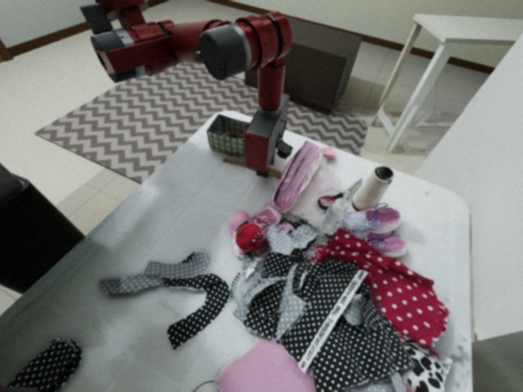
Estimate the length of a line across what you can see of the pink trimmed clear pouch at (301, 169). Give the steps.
Physical size ≈ 16.3 cm
Edges: (272, 204), (320, 148)
Size in the image = √((320 − 272)² + (204 − 148)²) = 74 px
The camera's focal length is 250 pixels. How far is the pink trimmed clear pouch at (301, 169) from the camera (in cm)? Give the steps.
Distance = focal length × physical size ÷ size in the image = 250 × 16.3 ÷ 74 = 55.1 cm
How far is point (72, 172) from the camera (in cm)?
148.0
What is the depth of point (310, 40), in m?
1.831
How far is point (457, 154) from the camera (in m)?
0.812
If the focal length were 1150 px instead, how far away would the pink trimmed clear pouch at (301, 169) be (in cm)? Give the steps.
Distance = focal length × physical size ÷ size in the image = 1150 × 16.3 ÷ 74 = 253.3 cm
